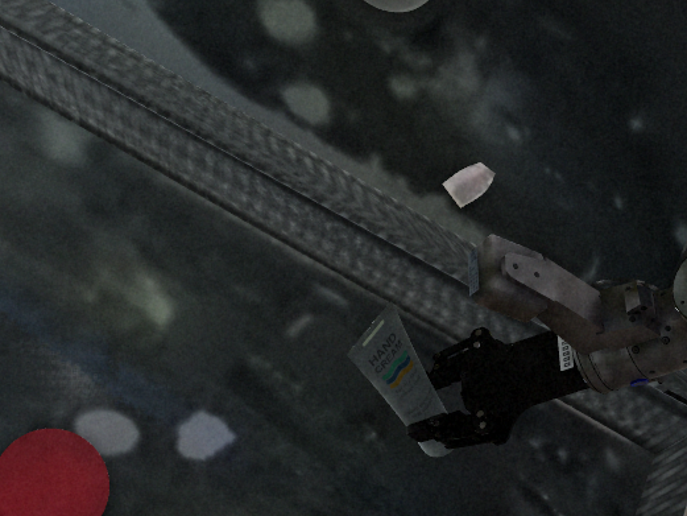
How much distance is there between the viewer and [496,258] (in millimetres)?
881

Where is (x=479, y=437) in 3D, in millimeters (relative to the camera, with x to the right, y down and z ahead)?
(101, 134, 995)

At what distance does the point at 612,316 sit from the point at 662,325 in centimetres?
3.5

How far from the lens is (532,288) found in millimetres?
879

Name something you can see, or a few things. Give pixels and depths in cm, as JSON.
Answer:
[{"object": "red round coaster", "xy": [30, 479], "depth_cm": 100.9}, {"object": "grey cream tube", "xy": [393, 382], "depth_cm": 99.3}]

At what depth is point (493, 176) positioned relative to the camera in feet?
4.098

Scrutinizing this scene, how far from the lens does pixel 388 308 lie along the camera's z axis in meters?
0.971

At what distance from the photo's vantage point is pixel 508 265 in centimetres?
87.7

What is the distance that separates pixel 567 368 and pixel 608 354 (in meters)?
0.035

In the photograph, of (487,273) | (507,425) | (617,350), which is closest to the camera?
(487,273)

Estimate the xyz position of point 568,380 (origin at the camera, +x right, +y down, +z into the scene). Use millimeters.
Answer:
(163, 89, 964)

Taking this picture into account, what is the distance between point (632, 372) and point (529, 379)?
77 mm

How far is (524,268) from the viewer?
88.4 centimetres

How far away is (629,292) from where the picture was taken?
918 mm

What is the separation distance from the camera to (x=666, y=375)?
3.250ft

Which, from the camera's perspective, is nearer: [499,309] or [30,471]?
[499,309]

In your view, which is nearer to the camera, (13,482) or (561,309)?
(561,309)

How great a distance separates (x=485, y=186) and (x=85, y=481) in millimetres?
463
